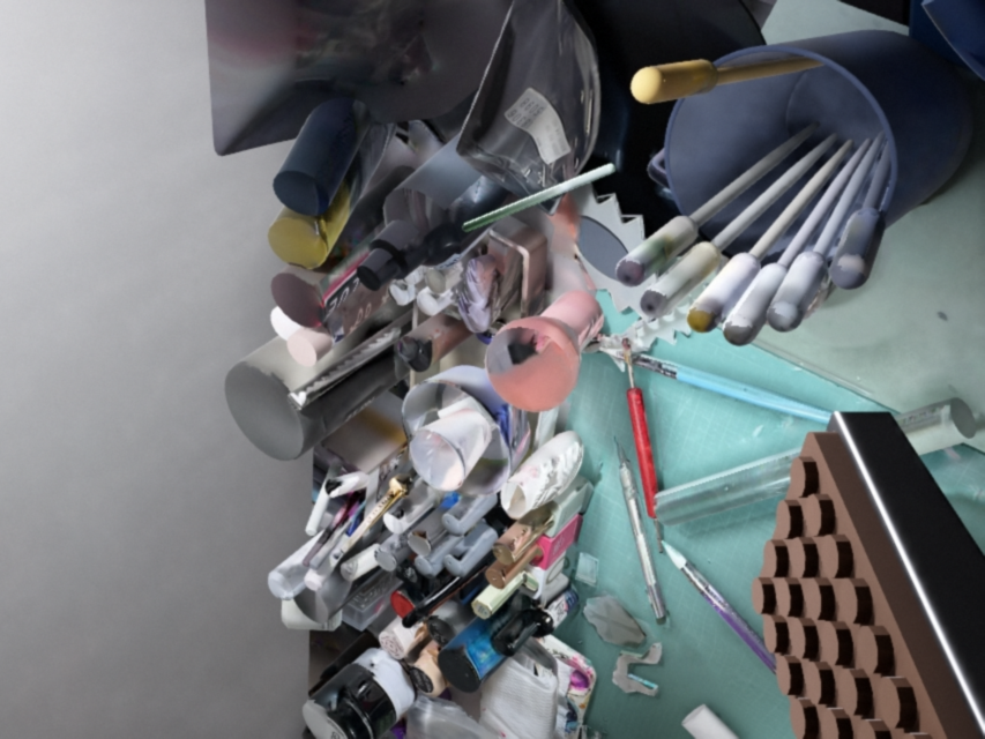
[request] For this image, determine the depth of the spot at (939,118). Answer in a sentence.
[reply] I'd say 41.6 centimetres.
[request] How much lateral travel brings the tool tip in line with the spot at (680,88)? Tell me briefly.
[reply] Approximately 10.9 centimetres right.
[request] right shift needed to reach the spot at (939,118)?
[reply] yes
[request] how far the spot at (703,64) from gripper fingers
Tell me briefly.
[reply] 33.7 centimetres in a straight line.
